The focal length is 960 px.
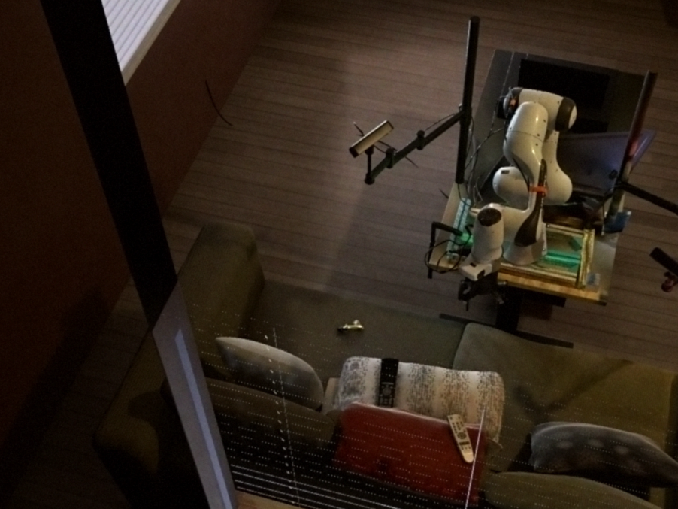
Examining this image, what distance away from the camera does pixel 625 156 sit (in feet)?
10.550

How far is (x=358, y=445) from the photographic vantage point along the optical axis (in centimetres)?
288.9

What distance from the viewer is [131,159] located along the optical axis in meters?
1.581

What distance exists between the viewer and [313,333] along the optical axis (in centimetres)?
365.0

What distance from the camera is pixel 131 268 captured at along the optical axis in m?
1.671

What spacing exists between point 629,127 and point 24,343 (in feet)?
8.225

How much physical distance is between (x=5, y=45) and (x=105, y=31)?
189.9 centimetres

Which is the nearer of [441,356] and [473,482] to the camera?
[473,482]

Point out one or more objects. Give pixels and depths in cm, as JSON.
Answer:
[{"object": "black remote control", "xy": [382, 402], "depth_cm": 324.8}, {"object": "grey pillow", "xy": [570, 461], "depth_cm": 293.9}]

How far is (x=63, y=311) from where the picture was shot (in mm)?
3885

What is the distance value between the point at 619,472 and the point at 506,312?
42.49 inches

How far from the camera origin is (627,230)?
4532 mm

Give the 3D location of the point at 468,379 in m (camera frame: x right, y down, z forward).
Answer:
(0.452, 0.435, 3.326)

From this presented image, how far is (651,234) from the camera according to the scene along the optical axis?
451.3 cm

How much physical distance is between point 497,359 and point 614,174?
78.8 cm

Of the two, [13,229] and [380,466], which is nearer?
[380,466]

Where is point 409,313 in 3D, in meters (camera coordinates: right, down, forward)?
(0.271, 0.226, 3.695)

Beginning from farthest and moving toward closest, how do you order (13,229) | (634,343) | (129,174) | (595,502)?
(634,343)
(13,229)
(595,502)
(129,174)
